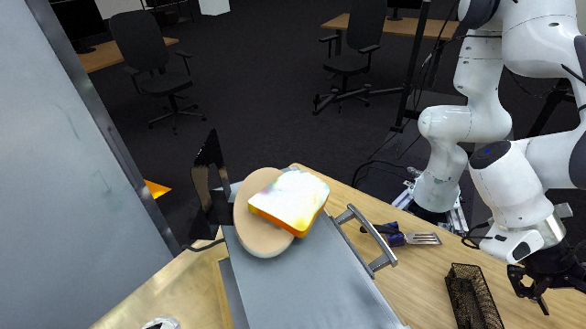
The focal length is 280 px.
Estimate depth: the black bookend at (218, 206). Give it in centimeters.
53

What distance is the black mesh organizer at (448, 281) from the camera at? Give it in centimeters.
64

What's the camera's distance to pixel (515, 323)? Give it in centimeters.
58

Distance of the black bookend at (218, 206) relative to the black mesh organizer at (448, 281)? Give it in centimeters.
55

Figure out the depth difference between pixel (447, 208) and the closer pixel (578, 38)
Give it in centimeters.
55

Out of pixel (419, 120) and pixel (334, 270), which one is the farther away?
pixel (419, 120)

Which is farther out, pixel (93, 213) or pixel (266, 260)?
pixel (93, 213)

